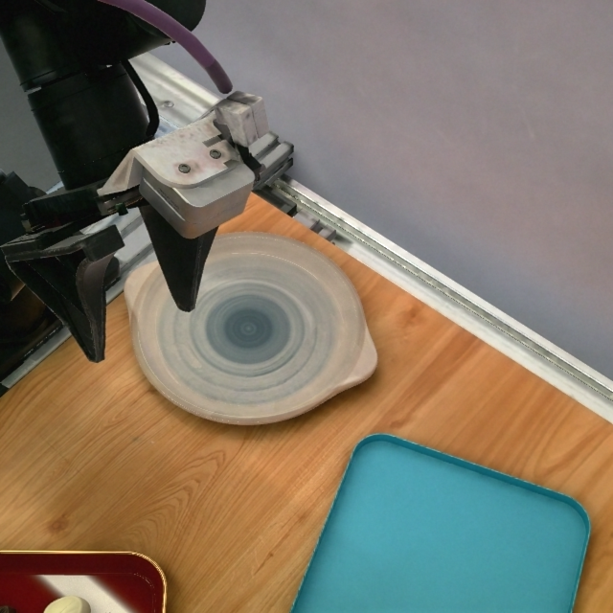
From the lens, pixel column 332, row 289 is about 902 mm away.
The estimated depth of pixel column 344, row 204 from the camera is 1028 mm.
Pixel column 510, row 355 lies at roughly 939 mm from the camera.
